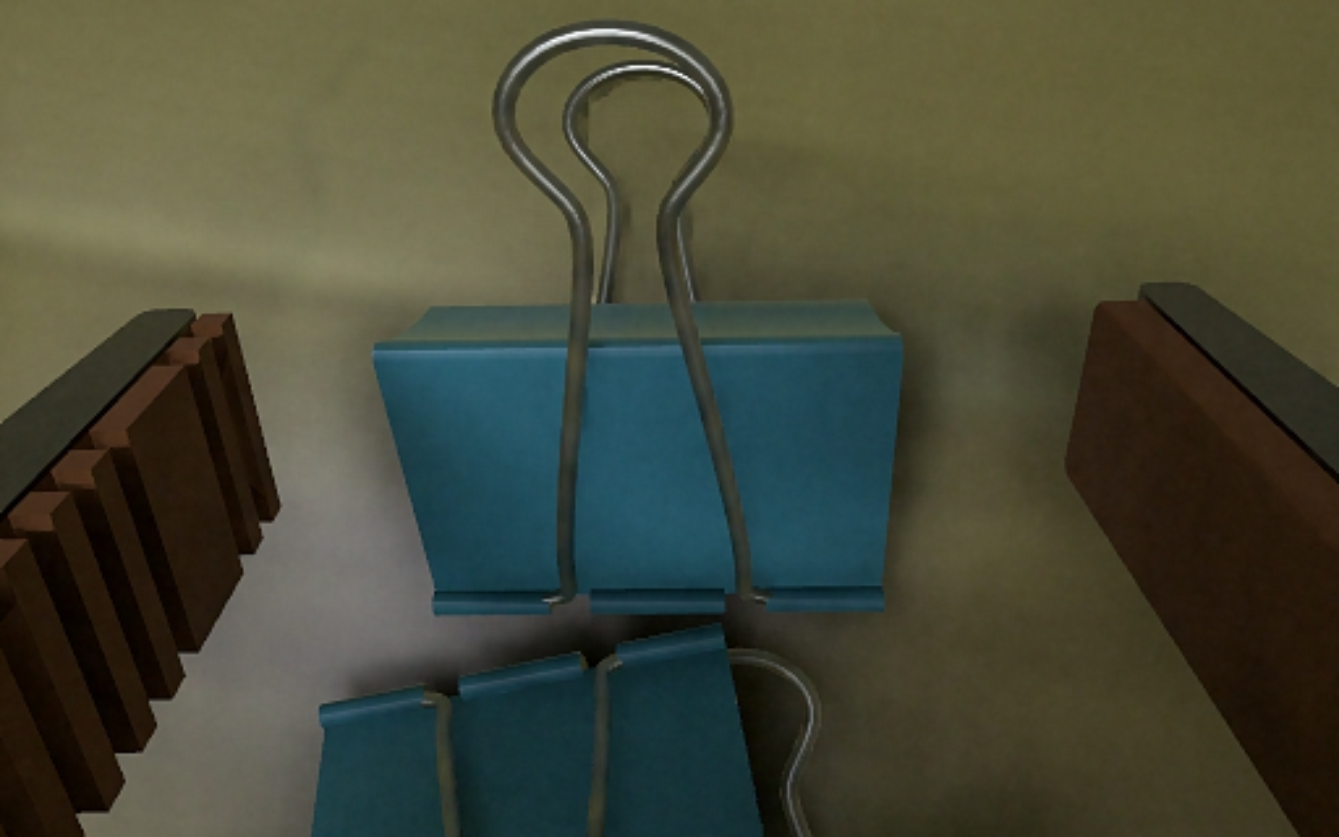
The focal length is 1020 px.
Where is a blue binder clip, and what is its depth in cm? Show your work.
Location: (610, 448)
Endpoints: (421, 318), (875, 314)
Size in pixels = √((875 - 421)² + (318 - 314)²) = 454 px
True size ≈ 4.3 cm
Depth = focal length · true size / size in pixels = 1020 · 4.3 / 454 = 9.7 cm
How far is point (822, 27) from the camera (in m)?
0.107
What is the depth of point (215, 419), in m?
0.067
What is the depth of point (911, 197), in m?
0.106
